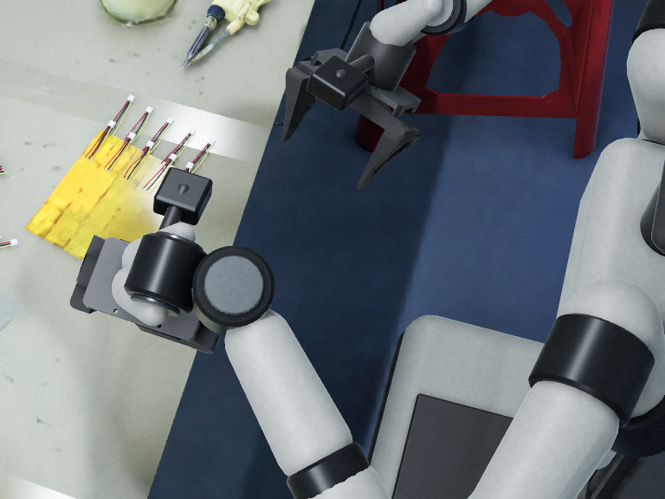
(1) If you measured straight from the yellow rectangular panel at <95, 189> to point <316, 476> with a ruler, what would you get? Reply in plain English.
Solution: The distance is about 0.54 metres.
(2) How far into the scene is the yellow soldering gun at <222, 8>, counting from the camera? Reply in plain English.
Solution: It's 1.68 metres away.
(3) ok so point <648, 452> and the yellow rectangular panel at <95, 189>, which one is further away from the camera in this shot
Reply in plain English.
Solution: The yellow rectangular panel at <95, 189> is more distant.
